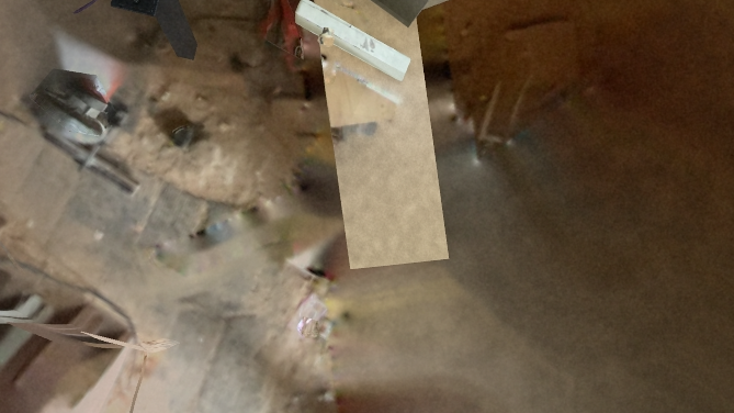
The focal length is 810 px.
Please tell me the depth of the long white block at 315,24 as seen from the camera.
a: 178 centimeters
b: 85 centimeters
a
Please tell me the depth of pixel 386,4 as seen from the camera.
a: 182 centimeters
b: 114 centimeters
a
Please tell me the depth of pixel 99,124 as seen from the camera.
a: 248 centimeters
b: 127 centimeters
a
